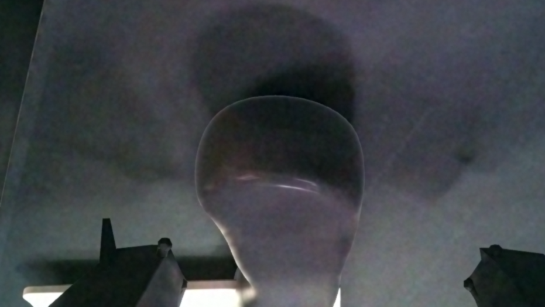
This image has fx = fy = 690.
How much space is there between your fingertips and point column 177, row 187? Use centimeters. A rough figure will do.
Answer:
2
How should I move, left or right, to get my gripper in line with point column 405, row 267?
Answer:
right
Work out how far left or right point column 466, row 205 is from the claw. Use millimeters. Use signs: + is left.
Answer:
-21
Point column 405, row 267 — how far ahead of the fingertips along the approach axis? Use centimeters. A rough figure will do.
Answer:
2
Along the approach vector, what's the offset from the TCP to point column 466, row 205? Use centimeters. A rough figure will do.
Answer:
1
